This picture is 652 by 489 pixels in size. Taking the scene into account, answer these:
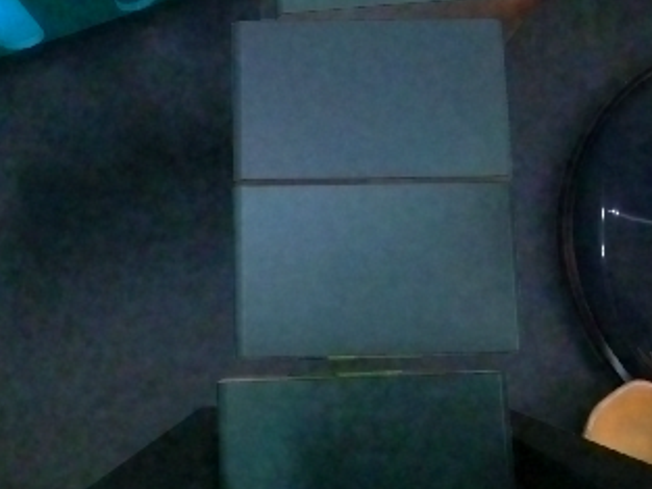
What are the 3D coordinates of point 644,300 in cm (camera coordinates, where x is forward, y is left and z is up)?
(17.5, -8.1, -1.5)

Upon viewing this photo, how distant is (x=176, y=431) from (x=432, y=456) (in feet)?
0.11

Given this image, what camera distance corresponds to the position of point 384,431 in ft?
0.26

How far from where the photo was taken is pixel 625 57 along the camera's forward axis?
8.01 inches

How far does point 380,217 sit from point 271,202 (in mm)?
14

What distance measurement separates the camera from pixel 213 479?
79mm

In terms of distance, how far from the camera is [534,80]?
0.654 feet

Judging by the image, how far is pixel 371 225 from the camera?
83 millimetres

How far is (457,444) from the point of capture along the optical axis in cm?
7.9

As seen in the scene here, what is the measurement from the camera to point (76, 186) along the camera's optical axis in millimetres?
179

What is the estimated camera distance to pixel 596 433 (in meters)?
0.17

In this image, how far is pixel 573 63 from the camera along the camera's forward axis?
201 millimetres

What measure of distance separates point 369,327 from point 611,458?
0.099ft

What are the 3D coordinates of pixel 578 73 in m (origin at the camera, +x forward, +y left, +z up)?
(0.201, -0.073, 0.049)

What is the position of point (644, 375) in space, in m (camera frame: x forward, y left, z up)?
(0.176, -0.081, -0.034)
